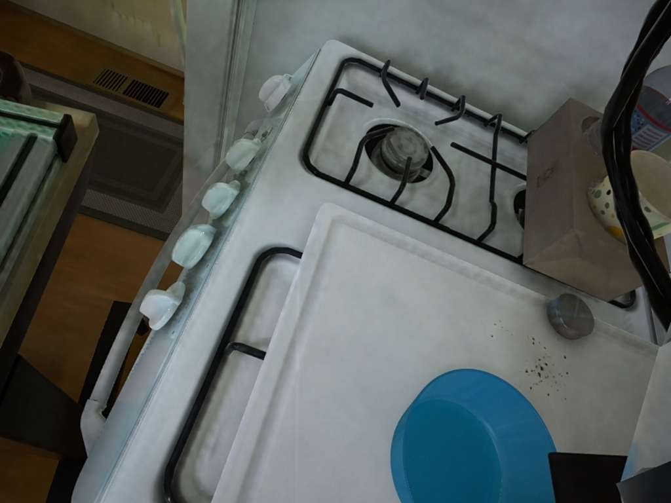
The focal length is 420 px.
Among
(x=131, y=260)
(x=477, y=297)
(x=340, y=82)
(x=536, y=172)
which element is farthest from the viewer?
(x=131, y=260)

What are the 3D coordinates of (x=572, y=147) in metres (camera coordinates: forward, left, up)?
(0.463, -0.262, 0.115)

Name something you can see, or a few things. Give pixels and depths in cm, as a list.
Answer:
- brown container (568, 212): 42.0 cm
- knob (222, 196): 46.4 cm
- stove grate (326, 101): 52.1 cm

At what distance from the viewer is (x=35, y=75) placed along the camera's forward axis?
1.503m

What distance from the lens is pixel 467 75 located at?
636mm

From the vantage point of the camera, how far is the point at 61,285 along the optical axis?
1201 mm

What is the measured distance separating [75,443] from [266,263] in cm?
65.6

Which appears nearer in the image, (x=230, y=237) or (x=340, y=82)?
(x=230, y=237)

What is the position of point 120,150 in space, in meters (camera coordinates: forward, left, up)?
(1.460, 0.750, 0.353)

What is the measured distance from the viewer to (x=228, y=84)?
2.468 ft

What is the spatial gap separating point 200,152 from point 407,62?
477 millimetres

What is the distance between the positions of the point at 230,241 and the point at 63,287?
1.058 metres

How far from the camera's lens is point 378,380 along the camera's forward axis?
12.93 inches

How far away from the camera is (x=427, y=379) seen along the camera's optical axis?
0.342 meters

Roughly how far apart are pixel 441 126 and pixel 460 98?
5.0 cm

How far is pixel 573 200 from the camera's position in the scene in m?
0.417

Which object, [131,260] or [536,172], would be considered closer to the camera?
[536,172]

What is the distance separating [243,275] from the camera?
0.380m
